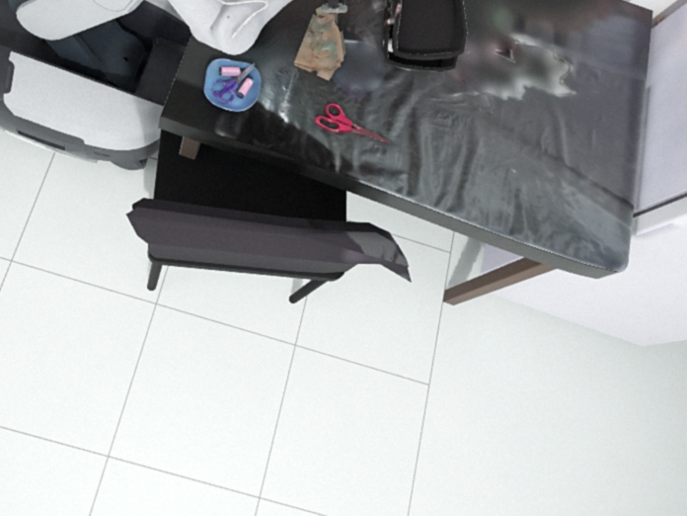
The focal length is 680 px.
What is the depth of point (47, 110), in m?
1.907
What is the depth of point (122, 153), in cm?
202.0
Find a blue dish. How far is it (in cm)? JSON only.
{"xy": [255, 90], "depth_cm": 154.3}
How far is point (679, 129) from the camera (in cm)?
159.4
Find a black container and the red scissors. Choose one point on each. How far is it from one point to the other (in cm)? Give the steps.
Black container: pixel (411, 26), depth: about 163.1 cm
Red scissors: pixel (343, 128), depth: about 155.7 cm
Offset across the image: about 30.4 cm
Depth offset = 163.1 - 155.7 = 7.4 cm
Total distance = sqrt(offset across the image^2 + depth offset^2) = sqrt(30.4^2 + 7.4^2) = 31.3 cm
